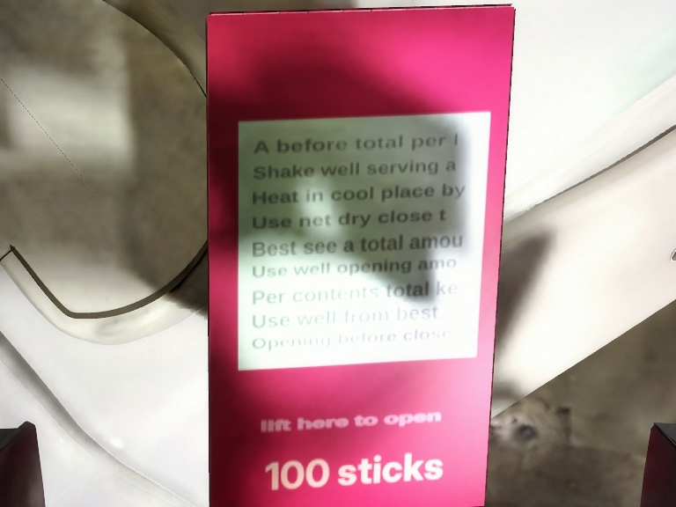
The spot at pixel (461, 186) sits 15.1 centimetres from the camera.
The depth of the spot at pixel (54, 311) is 29.0 centimetres.
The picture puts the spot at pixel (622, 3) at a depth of 27.6 centimetres.
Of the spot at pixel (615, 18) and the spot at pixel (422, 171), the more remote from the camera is the spot at pixel (615, 18).
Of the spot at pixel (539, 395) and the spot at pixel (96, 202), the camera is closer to the spot at pixel (96, 202).
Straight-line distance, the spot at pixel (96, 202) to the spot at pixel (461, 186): 18.4 centimetres.
